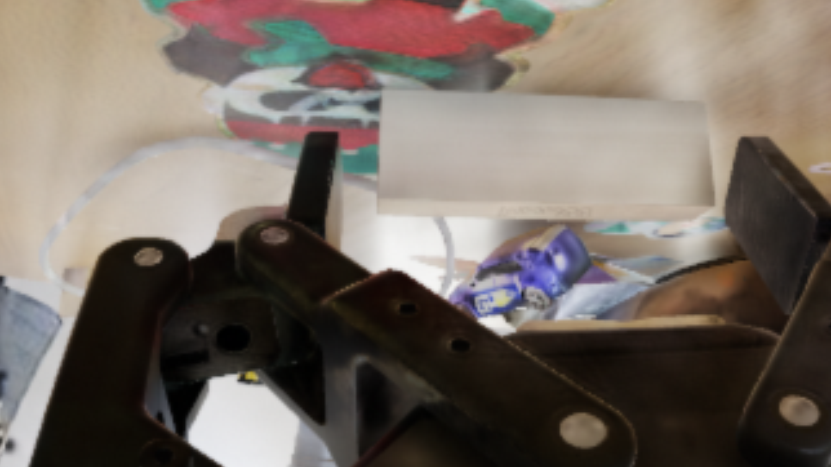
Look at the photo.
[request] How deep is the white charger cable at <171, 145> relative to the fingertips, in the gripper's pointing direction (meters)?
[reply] 0.031 meters more.
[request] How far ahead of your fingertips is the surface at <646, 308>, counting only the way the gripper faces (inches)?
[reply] Looks like 4.1 inches.
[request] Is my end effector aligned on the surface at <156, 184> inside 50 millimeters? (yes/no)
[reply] No.
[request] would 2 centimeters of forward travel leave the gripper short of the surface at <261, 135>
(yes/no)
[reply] Yes.
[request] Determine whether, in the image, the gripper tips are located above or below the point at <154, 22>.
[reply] The gripper tips appear below the point at <154, 22> in the image.
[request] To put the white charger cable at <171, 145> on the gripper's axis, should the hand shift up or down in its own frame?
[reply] The gripper should go down.
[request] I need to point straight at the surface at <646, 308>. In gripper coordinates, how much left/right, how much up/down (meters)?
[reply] Go 0.077 meters to the right and 0.129 meters down.
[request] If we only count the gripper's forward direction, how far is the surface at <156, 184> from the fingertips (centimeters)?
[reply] Looks like 6.9 centimeters.
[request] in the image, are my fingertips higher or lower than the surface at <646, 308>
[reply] The fingertips are higher in the image.
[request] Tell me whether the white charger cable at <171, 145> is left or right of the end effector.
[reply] Left, as far as I can tell.
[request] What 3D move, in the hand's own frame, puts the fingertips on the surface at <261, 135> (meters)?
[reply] The hand-frame displacement from the fingertips to the surface at <261, 135> is 0.067 meters to the left, 0.010 meters down and 0.032 meters forward.
